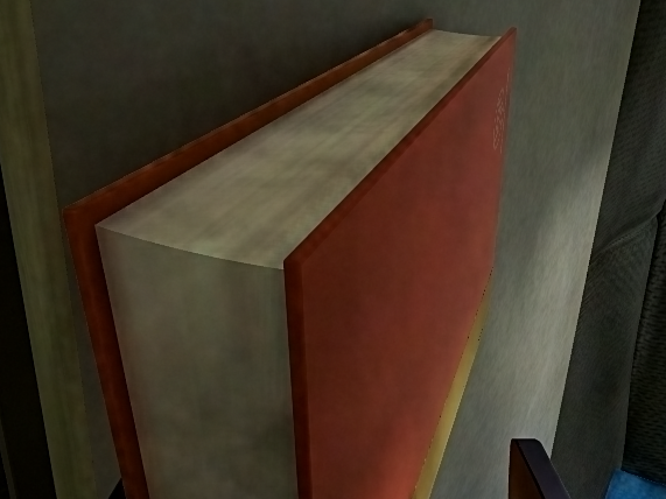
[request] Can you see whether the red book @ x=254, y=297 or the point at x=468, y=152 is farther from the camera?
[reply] The point at x=468, y=152.
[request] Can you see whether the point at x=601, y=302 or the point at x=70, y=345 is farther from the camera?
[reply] The point at x=601, y=302.
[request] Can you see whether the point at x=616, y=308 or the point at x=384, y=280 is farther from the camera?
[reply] The point at x=616, y=308.
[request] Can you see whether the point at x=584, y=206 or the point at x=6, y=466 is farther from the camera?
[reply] The point at x=584, y=206.
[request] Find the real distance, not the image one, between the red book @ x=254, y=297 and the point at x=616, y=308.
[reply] 113.4 centimetres.
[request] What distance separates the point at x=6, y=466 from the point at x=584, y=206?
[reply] 53.1 centimetres.
